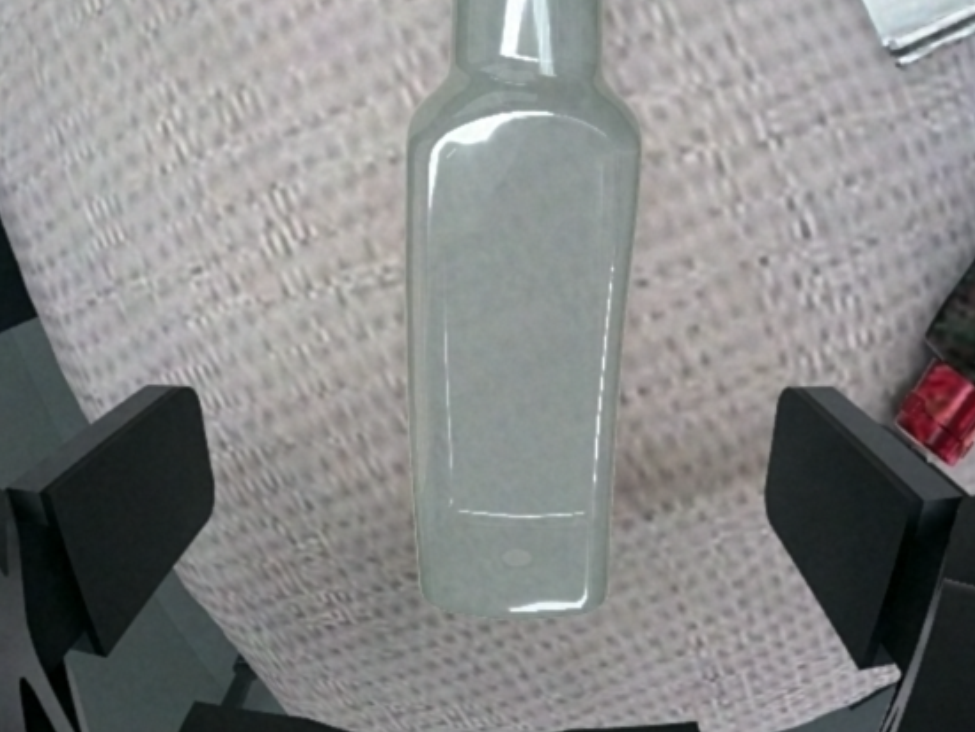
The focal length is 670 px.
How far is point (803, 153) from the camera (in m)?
0.20
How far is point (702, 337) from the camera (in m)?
0.22
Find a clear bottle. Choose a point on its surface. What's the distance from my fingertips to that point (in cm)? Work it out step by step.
Where the fingertips would meet: at (485, 436), depth ≈ 10.0 cm
Clear bottle: at (516, 474), depth ≈ 16.5 cm
Forward = object depth − fingertip depth = 16.5 − 10.0 = 6.5 cm
Right of the fingertips ≈ 0.5 cm
Down from the fingertips ≈ 2.0 cm
Distance = √(forward² + right² + down²) = √(6.5² + 0.5² + 2.0²) = 6.8 cm
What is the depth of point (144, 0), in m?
0.19
